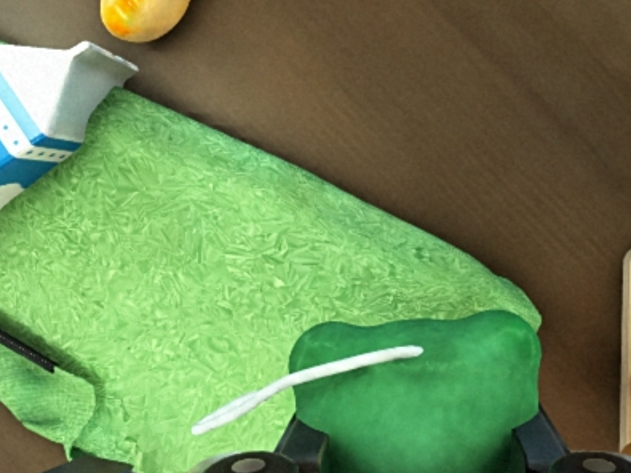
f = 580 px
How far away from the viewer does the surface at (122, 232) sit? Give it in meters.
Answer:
0.243 meters
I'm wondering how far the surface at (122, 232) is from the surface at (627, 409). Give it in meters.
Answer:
0.214 meters
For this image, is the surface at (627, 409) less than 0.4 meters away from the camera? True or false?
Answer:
True
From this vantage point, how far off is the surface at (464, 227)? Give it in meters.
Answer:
0.237 meters
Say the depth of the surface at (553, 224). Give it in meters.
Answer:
0.231 meters
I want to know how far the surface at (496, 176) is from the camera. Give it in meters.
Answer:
0.233 meters
